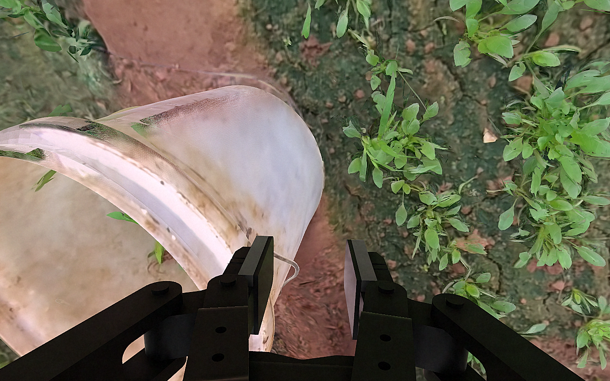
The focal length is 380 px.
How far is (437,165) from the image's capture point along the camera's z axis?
0.473 meters

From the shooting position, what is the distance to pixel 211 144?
0.297 m

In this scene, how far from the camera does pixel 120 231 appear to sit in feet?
1.478

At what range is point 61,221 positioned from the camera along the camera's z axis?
0.390 meters

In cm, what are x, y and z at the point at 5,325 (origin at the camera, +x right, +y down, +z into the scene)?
(-26.8, 12.1, 34.0)

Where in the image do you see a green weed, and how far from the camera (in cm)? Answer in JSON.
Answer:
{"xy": [371, 106], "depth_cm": 50.4}

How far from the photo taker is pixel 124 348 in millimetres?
92

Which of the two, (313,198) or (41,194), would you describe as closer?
(41,194)

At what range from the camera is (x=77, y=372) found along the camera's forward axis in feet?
0.267

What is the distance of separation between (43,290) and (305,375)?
391 millimetres

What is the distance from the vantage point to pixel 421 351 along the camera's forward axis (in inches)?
4.23

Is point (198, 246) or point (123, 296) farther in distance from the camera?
point (123, 296)

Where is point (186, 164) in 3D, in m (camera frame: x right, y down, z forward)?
(-0.082, -0.018, 0.263)

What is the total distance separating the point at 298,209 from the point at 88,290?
0.799 ft

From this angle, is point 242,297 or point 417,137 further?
point 417,137

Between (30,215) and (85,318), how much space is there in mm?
117

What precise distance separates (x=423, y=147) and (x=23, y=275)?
0.451 meters

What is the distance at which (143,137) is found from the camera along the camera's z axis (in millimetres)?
264
